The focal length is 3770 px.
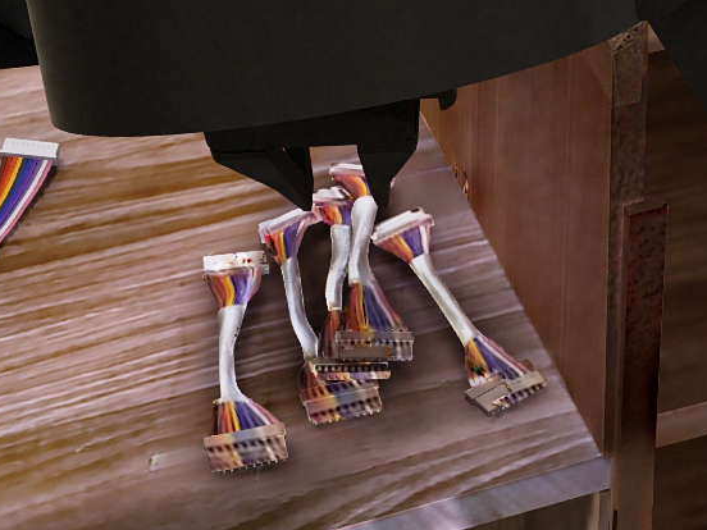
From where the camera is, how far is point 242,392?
1335 millimetres

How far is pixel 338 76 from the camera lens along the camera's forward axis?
0.69 m

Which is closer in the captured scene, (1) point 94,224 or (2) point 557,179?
(2) point 557,179

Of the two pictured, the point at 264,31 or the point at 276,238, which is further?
the point at 276,238

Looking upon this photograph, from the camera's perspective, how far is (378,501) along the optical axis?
1.30m

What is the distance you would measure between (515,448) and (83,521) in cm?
15.2

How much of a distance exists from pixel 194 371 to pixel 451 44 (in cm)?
66.1

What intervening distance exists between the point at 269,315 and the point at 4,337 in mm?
96

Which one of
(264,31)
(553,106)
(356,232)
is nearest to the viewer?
(264,31)

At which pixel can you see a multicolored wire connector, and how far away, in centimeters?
(3, 208), 140.2 centimeters

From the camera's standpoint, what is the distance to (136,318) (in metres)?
1.36

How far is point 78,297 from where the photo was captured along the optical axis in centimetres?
137.1

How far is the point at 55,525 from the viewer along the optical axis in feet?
4.23

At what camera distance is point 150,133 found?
70.3 cm

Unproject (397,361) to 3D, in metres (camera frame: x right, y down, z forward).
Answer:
(0.016, 0.035, 1.345)

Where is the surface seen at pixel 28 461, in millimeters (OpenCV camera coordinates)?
(-113, 68, 1311)

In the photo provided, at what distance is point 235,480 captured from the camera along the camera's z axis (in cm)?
130.3

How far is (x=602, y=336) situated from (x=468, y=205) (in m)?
0.14
